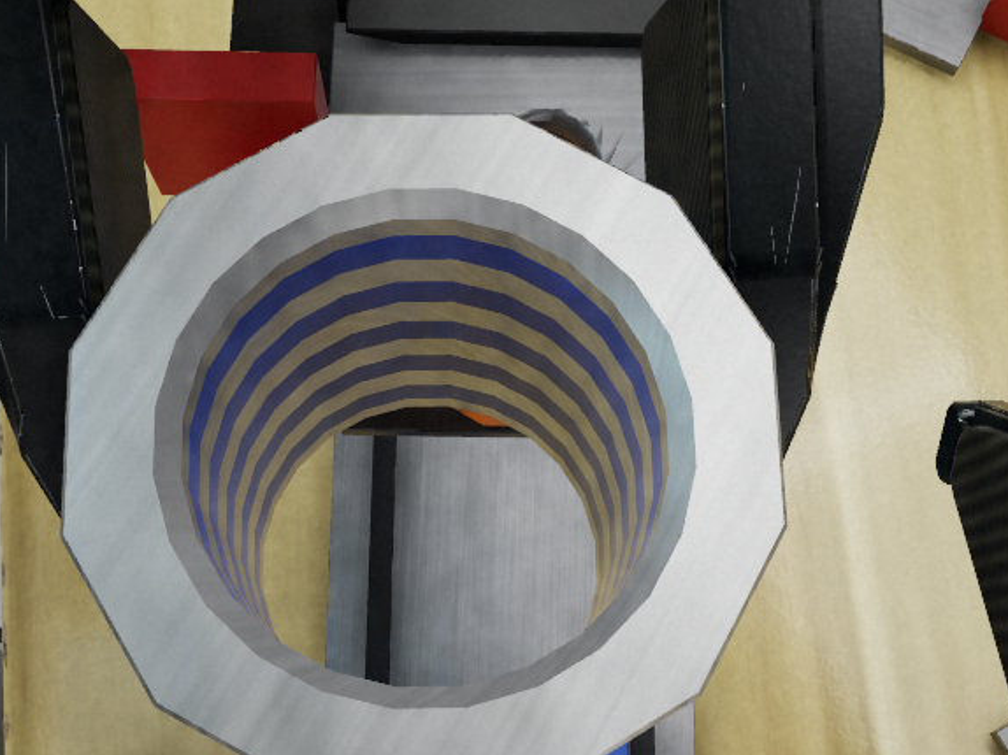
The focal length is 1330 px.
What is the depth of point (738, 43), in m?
0.102
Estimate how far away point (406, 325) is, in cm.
10.9
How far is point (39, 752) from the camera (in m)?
0.352
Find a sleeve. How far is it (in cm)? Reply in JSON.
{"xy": [297, 337], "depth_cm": 10.2}
